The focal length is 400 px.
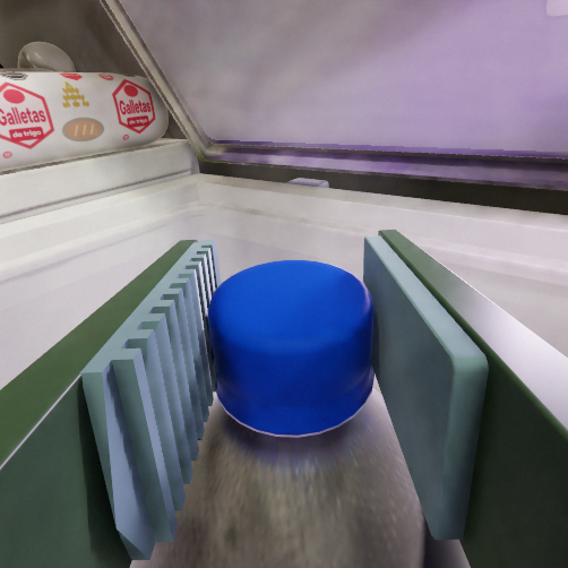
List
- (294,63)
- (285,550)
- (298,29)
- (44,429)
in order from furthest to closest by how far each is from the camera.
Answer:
(294,63) → (298,29) → (285,550) → (44,429)

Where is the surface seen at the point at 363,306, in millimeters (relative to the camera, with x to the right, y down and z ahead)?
(13, 4, 66)

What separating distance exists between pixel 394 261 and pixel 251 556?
56 mm

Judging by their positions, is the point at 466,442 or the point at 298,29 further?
the point at 298,29

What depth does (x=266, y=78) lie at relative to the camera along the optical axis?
375 millimetres

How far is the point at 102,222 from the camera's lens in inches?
17.17

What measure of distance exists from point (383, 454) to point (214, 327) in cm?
4.2

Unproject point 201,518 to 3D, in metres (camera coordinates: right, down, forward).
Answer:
(-0.015, 0.044, 0.075)

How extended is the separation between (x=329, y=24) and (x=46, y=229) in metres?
0.32

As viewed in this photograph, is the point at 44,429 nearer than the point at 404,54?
Yes

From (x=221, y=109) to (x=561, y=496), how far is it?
475 millimetres

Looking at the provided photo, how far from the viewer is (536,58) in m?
0.25

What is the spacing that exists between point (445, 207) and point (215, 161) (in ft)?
1.12

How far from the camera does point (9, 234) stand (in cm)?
37.0

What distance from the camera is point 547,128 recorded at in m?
0.28

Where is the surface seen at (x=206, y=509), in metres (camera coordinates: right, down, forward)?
(-0.015, 0.042, 0.074)

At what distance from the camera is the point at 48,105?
42.4 centimetres

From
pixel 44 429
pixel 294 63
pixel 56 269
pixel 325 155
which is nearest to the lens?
pixel 44 429

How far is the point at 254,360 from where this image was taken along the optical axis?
6.0 centimetres

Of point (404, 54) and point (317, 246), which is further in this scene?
point (317, 246)

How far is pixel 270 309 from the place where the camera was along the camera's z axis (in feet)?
0.22

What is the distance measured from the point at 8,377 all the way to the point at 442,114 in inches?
17.89

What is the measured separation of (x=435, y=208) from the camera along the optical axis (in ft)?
1.18
